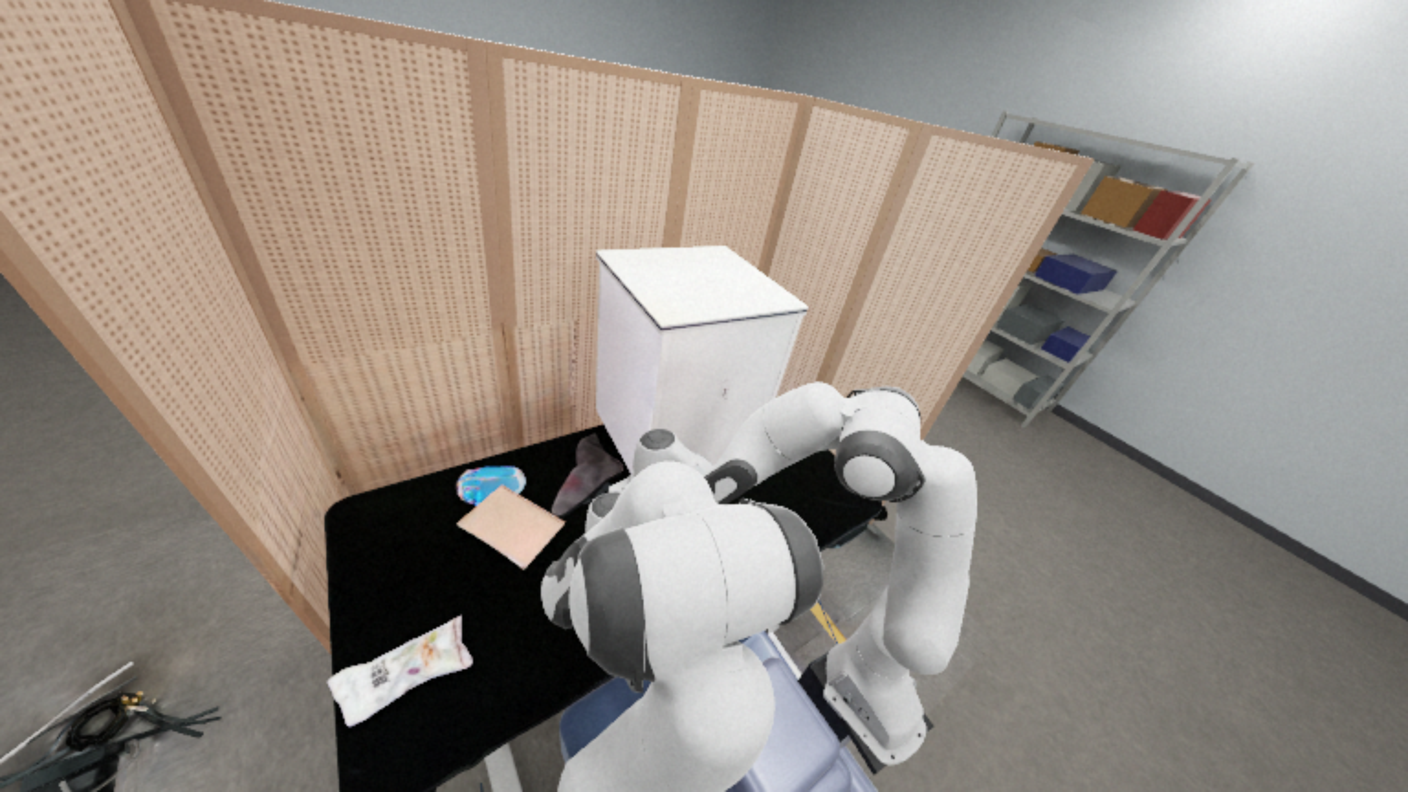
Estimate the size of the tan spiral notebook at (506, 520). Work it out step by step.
Real size: about 20.5 cm
Edge pixels: (480, 503), (544, 546)
Size in pixels = sqrt((544 - 480)^2 + (546 - 503)^2) = 77 px
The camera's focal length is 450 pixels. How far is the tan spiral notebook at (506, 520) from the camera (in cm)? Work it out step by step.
Distance = focal length * real size / size in pixels = 450 * 20.5 / 77 = 119.8 cm
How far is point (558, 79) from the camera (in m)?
1.025
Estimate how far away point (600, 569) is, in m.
0.331
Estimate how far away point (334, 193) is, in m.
0.978
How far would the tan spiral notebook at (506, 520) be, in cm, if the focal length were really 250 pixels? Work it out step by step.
Distance = focal length * real size / size in pixels = 250 * 20.5 / 77 = 66.6 cm
